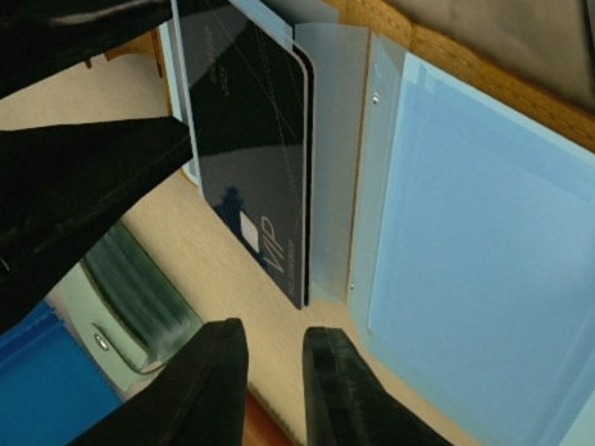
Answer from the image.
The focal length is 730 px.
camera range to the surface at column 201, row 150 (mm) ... 213
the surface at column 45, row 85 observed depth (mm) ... 311
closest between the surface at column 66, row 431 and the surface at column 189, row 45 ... surface at column 189, row 45
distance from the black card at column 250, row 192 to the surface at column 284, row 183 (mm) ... 23
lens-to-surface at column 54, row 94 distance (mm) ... 309
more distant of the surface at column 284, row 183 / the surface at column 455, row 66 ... surface at column 284, row 183
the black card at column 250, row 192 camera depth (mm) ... 195
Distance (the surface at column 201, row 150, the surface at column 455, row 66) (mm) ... 99
